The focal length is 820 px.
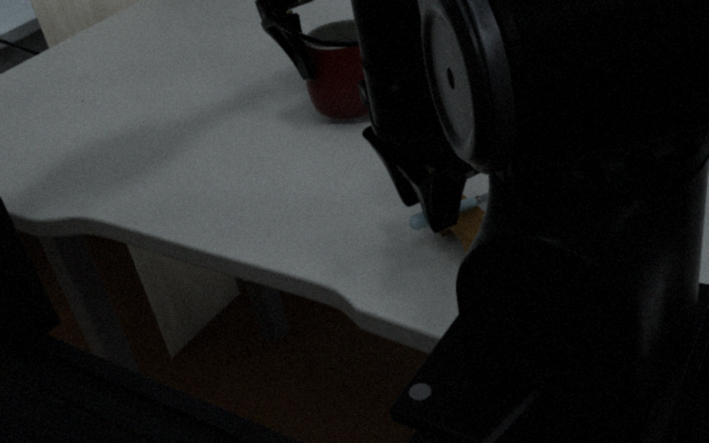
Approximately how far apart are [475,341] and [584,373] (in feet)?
0.123

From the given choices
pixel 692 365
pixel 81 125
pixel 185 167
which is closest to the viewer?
pixel 692 365

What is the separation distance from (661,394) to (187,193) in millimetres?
596

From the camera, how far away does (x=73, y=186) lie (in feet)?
2.820

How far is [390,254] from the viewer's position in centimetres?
67.2

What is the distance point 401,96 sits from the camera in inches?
21.30

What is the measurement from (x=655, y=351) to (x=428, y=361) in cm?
9.8

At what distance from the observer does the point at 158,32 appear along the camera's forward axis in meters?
1.219

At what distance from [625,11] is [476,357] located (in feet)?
0.406

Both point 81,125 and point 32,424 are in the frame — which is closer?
point 32,424

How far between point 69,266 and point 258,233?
60.8 centimetres

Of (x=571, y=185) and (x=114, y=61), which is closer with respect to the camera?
(x=571, y=185)

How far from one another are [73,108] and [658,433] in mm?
913

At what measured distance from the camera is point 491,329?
271mm

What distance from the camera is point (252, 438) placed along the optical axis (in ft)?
1.213

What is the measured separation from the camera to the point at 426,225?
2.103ft

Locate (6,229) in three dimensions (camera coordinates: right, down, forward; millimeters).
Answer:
(-180, 4, 422)

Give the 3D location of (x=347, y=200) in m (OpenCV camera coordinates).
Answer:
(-0.006, -0.019, 0.750)

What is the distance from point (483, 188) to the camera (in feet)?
2.395

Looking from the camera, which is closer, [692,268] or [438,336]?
[692,268]

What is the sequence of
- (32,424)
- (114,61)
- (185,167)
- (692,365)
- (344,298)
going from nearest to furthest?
(692,365)
(32,424)
(344,298)
(185,167)
(114,61)

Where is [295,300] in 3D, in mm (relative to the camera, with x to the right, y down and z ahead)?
(-131, 177, 1831)

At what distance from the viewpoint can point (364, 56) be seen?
21.28 inches
